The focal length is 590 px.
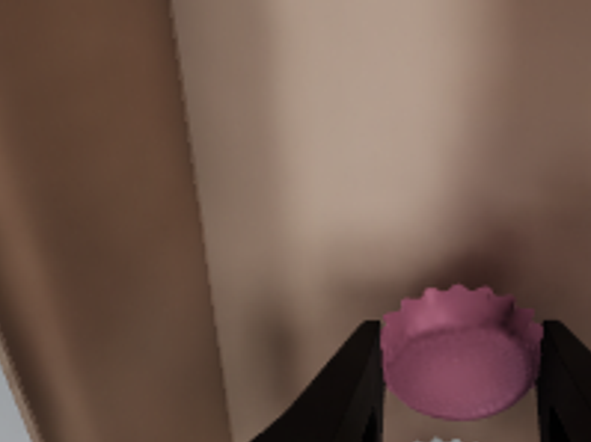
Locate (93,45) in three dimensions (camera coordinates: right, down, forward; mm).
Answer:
(-23, -21, 86)

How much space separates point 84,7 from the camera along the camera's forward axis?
0.276ft

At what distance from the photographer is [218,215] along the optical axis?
0.11 metres

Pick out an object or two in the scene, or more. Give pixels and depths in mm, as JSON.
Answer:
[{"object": "pink bottle cap", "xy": [470, 378], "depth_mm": 94}]

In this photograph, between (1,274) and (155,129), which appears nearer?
(1,274)

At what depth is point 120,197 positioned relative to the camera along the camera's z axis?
0.09 m

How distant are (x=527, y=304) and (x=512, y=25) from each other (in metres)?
0.05

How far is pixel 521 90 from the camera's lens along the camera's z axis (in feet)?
0.29

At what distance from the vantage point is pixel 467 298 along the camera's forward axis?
92 millimetres

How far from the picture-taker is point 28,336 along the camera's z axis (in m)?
0.08

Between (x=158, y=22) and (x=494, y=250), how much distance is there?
0.207 feet

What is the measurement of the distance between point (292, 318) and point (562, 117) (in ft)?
0.21

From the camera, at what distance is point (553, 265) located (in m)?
0.10

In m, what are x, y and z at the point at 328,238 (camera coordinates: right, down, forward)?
(0.007, 0.003, 0.108)

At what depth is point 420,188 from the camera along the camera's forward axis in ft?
0.33

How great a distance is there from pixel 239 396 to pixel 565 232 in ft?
0.25
